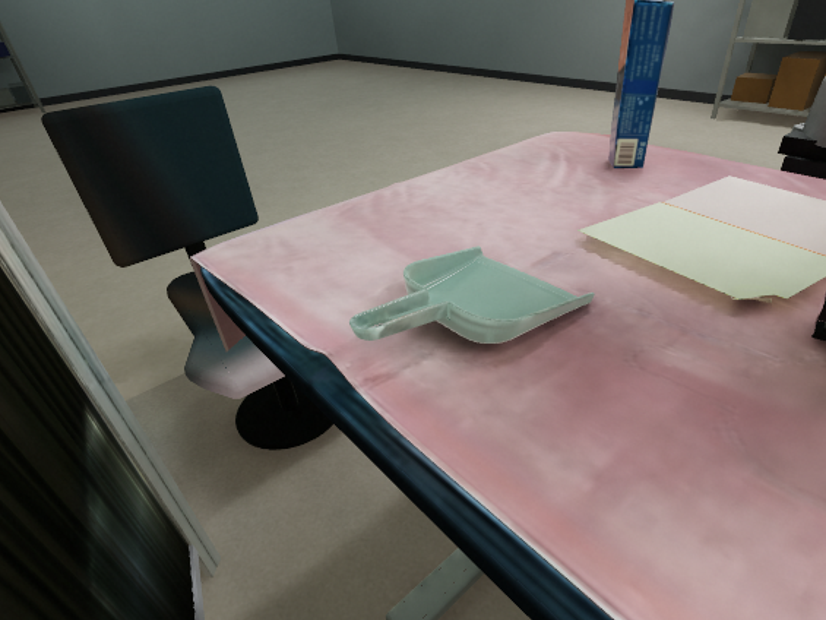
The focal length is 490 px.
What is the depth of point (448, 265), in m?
0.50
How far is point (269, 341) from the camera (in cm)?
43.6
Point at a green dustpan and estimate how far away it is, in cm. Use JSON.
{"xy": [493, 316], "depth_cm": 44.3}
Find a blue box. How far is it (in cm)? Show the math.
Location: (646, 31)
Edge pixels: (617, 79), (659, 84)
Apparent size = √((659 − 617)² + (84 − 79)²) = 42 px
Real size ≈ 5.8 cm
Depth = focal length × real size ÷ apparent size = 490 × 5.8 ÷ 42 = 67.7 cm
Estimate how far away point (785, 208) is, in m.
0.59
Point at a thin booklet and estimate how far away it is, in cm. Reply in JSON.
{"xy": [798, 231], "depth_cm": 54.0}
